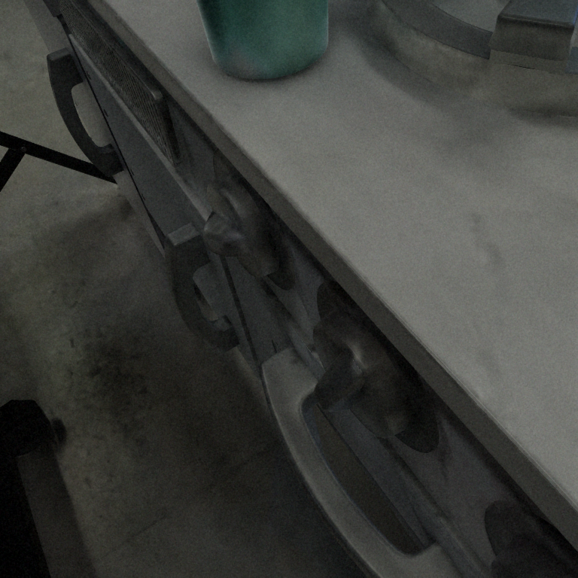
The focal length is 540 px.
Work out whether the spot at pixel [162, 199] or the spot at pixel [173, 266] is the more distant one.
The spot at pixel [162, 199] is the more distant one.
How far are the spot at pixel [302, 56] and the spot at pixel [173, 266] from each other?
It's about 170 mm.
Compare the depth of the spot at pixel [448, 181] and the spot at pixel [405, 63]. Which is farther?
The spot at pixel [405, 63] is the more distant one.
At what distance from the camera does the spot at pixel [302, 56] appear?
About 163 mm.
Find the depth of the spot at pixel [560, 111].
142 mm from the camera.
Tell me how far into the scene the spot at pixel [345, 306] sits, measured from the camera.
The spot at pixel [345, 306] sits about 155 mm away.
